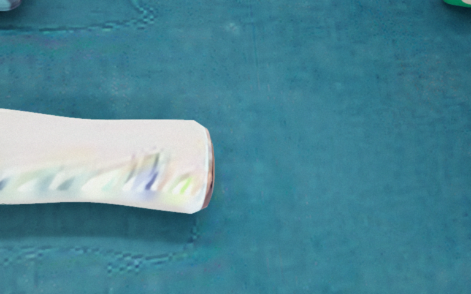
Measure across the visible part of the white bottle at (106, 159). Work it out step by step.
Actual size ≈ 5.8 cm
Edges: (104, 203), (108, 120)
Size in pixels = √((108 - 104)² + (203 - 120)²) = 83 px
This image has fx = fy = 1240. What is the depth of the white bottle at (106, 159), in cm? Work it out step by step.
Distance = focal length × actual size / size in pixels = 1240 × 5.8 / 83 = 86.7 cm
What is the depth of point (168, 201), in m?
0.86
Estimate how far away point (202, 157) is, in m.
0.85
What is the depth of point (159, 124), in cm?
86.3
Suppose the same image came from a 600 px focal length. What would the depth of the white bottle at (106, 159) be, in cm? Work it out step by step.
Distance = focal length × actual size / size in pixels = 600 × 5.8 / 83 = 41.9 cm
